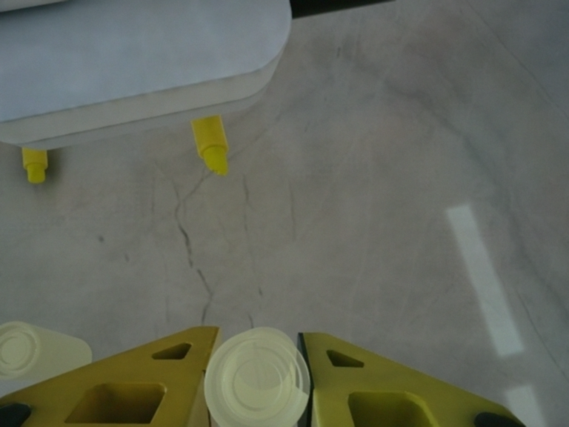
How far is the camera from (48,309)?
0.572ft

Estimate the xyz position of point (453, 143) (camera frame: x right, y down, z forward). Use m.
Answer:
(0.068, -0.028, 0.203)

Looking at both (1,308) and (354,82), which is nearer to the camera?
(1,308)

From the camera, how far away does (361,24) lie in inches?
8.69

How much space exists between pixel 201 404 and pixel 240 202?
0.12 meters

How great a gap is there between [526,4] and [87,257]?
217mm

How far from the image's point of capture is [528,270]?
18.6 cm

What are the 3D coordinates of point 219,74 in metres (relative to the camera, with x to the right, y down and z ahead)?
(-0.007, -0.015, 0.055)

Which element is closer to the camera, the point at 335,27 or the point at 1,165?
the point at 1,165

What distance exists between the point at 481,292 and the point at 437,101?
0.08 m

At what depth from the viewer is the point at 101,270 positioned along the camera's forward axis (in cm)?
18.0

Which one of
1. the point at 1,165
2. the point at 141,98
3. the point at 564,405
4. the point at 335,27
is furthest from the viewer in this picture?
the point at 335,27

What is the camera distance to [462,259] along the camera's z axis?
0.19 m

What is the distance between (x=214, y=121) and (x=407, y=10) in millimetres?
135

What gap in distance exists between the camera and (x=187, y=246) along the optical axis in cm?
18.4

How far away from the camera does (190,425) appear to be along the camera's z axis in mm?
62

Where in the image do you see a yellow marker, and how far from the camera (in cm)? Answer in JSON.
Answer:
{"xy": [37, 173], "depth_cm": 18.1}

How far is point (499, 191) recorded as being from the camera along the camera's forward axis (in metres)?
0.20
